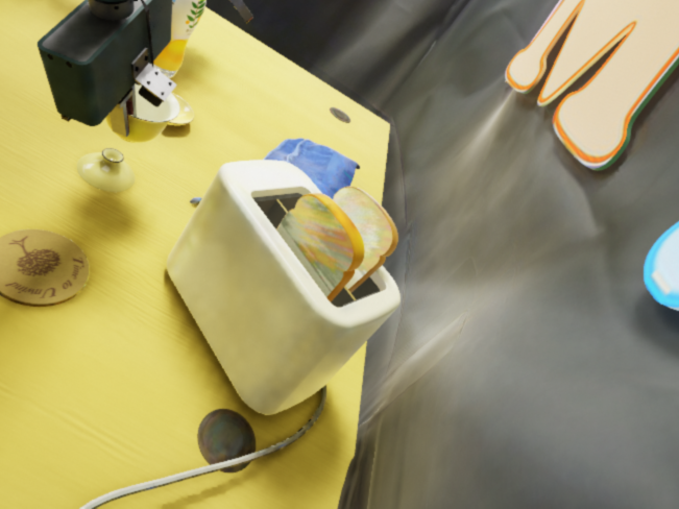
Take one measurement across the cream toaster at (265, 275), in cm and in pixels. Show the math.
Real size ≈ 21.9 cm
Endpoints: (201, 199), (342, 368)
Size in pixels = √((342 − 201)² + (368 − 199)²) = 220 px
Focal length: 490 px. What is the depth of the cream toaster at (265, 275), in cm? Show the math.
Depth = focal length × real size ÷ size in pixels = 490 × 21.9 ÷ 220 = 48.8 cm
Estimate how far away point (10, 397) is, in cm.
40.2
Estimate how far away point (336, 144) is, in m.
1.072
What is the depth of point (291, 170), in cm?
55.7
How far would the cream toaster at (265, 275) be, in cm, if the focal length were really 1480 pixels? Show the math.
Depth = focal length × real size ÷ size in pixels = 1480 × 21.9 ÷ 220 = 147.3 cm
